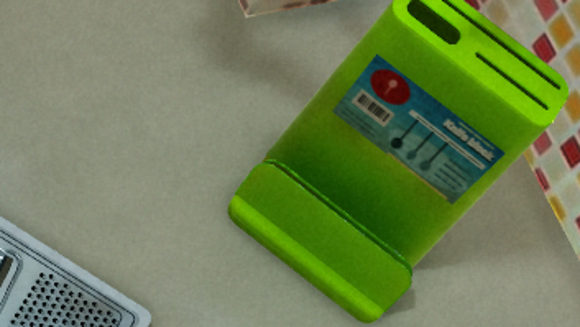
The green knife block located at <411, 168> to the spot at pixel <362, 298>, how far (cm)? Close to 10.8 centimeters.
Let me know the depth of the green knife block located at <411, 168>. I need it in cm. Around 91.9 centimeters.
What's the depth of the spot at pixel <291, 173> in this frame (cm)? I'd say 94.7 centimeters.
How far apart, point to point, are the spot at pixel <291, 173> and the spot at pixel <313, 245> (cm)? Roughly 5.6 centimeters.
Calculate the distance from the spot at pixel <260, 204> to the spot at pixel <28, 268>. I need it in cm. roughly 17.4 centimeters
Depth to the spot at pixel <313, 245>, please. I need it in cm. Roughly 96.8 centimeters from the viewpoint.
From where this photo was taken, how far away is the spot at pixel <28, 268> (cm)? 88.0 centimeters from the camera.
